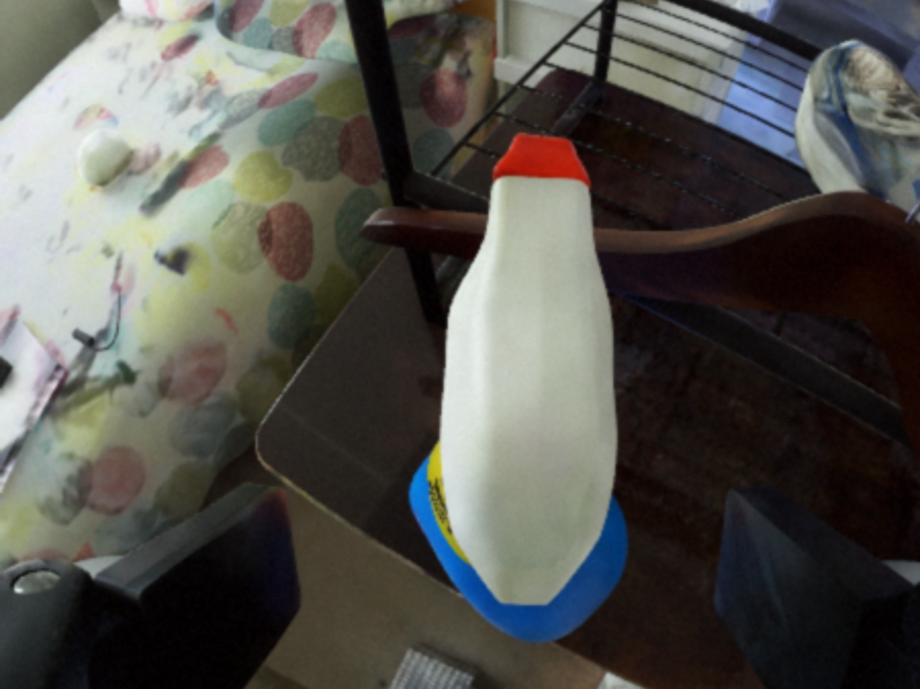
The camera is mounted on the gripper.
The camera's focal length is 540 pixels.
* **the black metal rack located at column 403, row 180 lateral position vs fingertips:** Left 0.06 m.
* **end effector lateral offset to the brown wooden hanger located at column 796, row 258:** Right 0.09 m.
* **pixel column 669, row 604 alignment move from the gripper axis:** Right 0.10 m, down 0.15 m.
* **fingertip-to-pixel column 667, row 559 lateral offset:** Right 0.10 m.
* **vertical TCP jog to the brown wooden hanger in wrist frame:** Up 0.05 m.
* **remaining stroke from fingertips to the black metal rack located at column 403, row 180:** 0.18 m.
* **hand lateral shift for pixel column 837, row 401:** Right 0.14 m.
